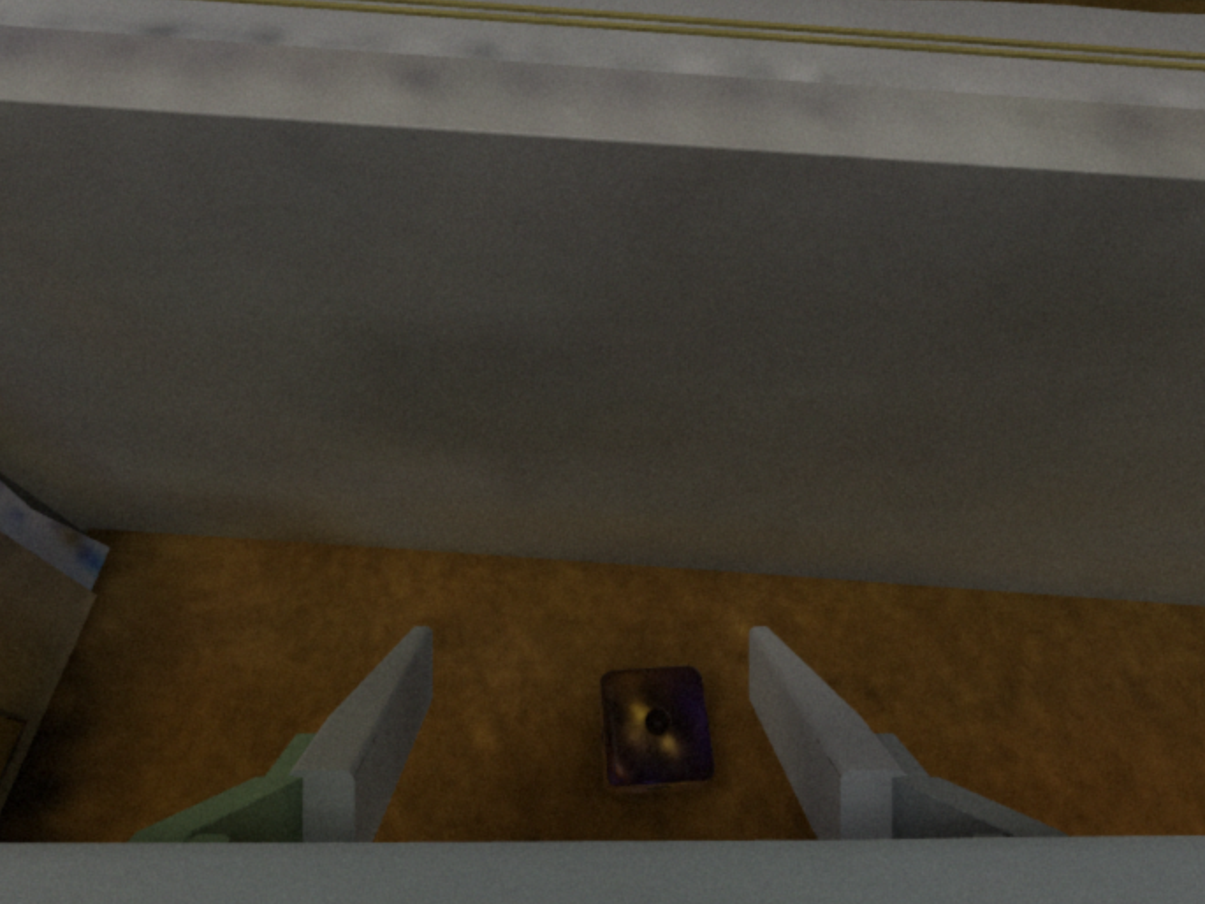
<question>Determine whether the dark brown block at column 649, row 704 is wider than 2.9 inches.</question>
<answer>nope</answer>
